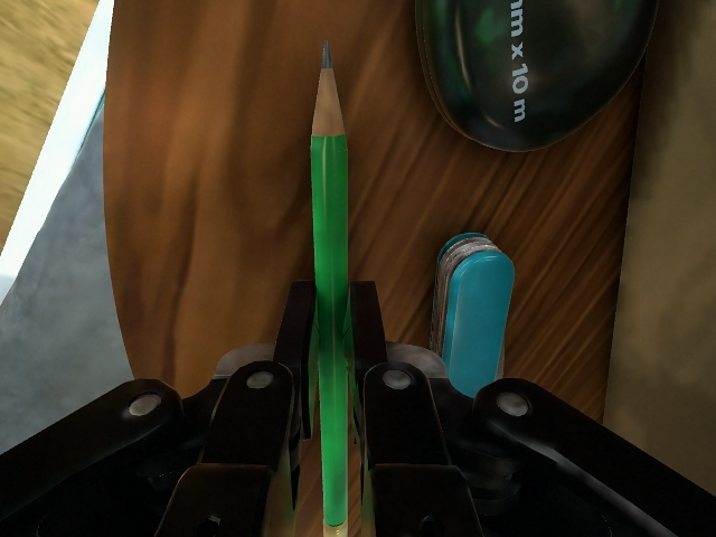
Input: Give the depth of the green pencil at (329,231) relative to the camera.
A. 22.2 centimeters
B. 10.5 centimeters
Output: B
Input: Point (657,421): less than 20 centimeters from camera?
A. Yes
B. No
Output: A
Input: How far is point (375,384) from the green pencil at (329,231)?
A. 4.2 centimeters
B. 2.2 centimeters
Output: A
